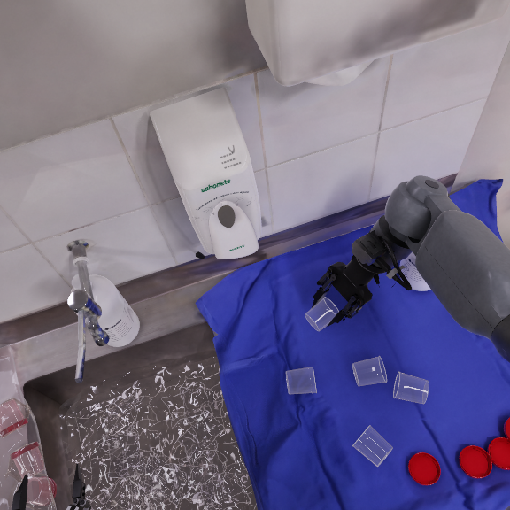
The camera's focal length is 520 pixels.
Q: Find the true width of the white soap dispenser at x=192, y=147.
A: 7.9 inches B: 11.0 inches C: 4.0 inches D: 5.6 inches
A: C
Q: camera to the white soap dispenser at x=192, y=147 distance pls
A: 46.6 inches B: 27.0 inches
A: B
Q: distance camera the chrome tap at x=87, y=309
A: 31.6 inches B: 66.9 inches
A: A
